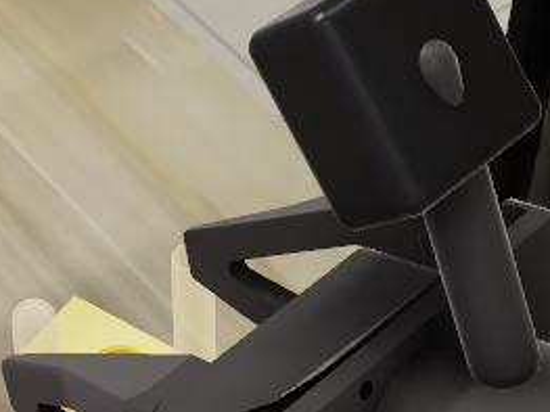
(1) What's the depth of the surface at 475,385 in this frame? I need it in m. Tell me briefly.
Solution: Somewhere near 0.368 m.
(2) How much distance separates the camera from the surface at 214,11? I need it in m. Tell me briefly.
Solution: It's 2.064 m away.
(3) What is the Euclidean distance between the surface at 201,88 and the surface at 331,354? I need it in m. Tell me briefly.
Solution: Close to 0.501 m.
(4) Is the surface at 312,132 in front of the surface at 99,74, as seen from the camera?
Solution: Yep
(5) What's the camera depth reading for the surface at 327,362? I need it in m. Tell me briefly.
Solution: 0.374 m from the camera.
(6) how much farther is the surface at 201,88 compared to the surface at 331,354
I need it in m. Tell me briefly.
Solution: Close to 0.492 m.
